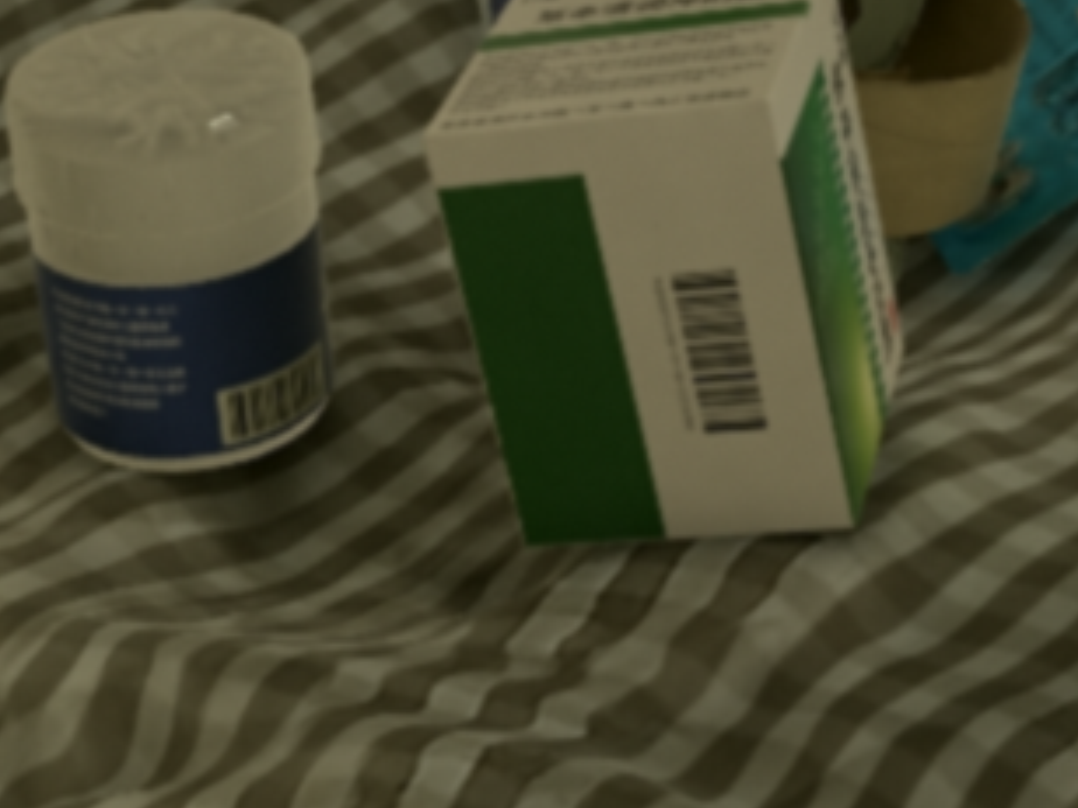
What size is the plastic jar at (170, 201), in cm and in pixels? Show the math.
Physical size: about 9.7 cm
Endpoints: (148, 10), (203, 468)
Size in pixels = sqrt((203 - 148)^2 + (468 - 10)^2) = 461 px
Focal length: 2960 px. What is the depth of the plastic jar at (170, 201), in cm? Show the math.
Distance = focal length * physical size / size in pixels = 2960 * 9.7 / 461 = 62.3 cm
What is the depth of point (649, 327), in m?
0.547
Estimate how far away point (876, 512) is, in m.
0.567
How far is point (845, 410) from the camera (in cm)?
55.5
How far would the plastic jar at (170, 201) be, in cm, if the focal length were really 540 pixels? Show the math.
Distance = focal length * physical size / size in pixels = 540 * 9.7 / 461 = 11.4 cm
